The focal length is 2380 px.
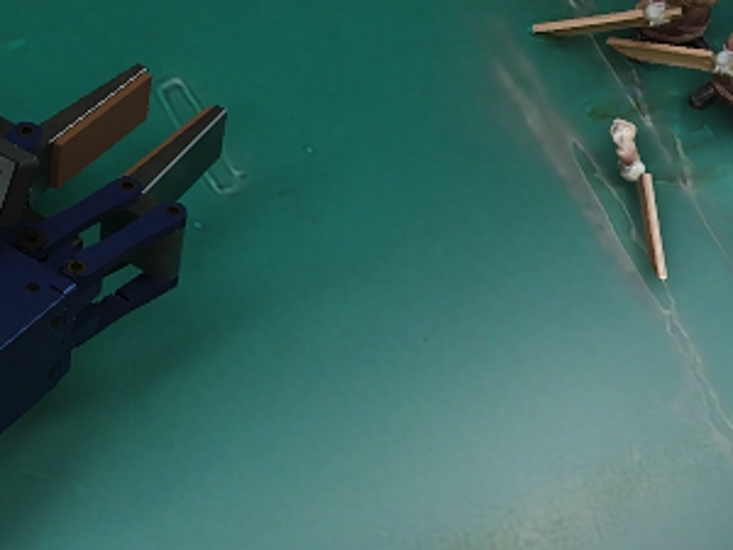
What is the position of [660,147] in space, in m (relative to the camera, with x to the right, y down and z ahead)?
(0.118, -0.051, 0.963)

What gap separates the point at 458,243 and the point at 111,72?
0.15m

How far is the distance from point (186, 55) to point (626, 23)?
179mm

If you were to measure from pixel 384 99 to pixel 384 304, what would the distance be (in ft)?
0.29

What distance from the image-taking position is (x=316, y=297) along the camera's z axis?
882mm

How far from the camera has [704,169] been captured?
965 mm

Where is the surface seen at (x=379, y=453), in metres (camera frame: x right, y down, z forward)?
(0.005, 0.064, 0.861)

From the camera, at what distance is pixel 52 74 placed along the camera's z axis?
890 mm

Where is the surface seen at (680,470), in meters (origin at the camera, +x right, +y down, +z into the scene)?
(0.118, 0.073, 0.897)

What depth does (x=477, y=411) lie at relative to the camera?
881 millimetres

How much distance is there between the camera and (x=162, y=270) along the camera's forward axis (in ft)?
2.58

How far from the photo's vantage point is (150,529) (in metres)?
0.82

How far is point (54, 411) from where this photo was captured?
82.8 cm

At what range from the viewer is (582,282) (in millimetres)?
922

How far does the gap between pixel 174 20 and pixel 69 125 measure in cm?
12.2

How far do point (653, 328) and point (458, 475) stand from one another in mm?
108

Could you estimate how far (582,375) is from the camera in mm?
903
